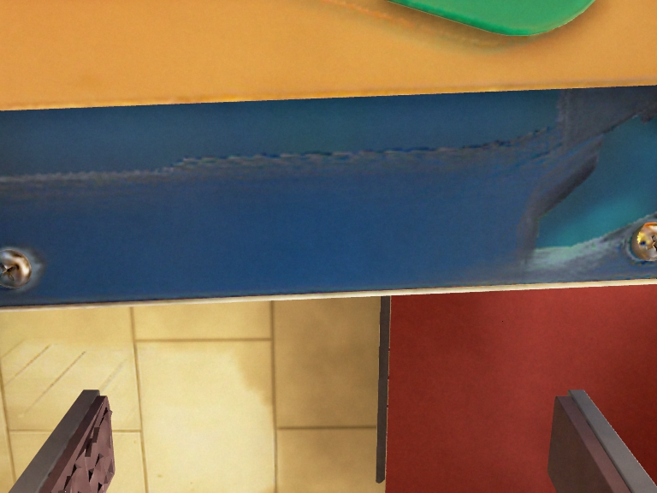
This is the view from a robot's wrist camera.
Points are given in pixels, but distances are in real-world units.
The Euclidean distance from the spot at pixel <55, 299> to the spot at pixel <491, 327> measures 77 centimeters.
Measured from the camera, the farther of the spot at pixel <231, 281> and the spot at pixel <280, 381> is the spot at pixel <280, 381>.
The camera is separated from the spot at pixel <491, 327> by 85 centimeters.
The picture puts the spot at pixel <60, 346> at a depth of 114 centimeters.
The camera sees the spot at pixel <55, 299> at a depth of 12 centimeters.
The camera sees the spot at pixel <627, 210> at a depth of 12 centimeters.
